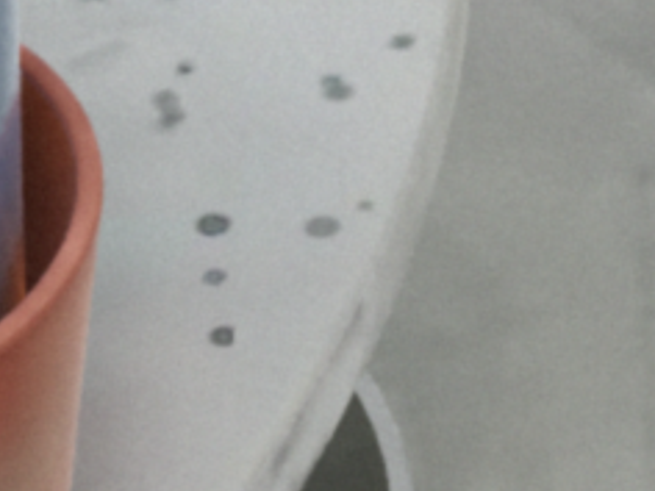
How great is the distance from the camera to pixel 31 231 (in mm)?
631

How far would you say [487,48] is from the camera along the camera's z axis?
5.149 ft

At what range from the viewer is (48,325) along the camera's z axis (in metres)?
0.602

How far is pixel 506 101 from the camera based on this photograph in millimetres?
1556

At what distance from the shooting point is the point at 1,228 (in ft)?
1.997

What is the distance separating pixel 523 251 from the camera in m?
1.518

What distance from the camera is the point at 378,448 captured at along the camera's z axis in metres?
1.474

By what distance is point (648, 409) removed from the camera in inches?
58.20
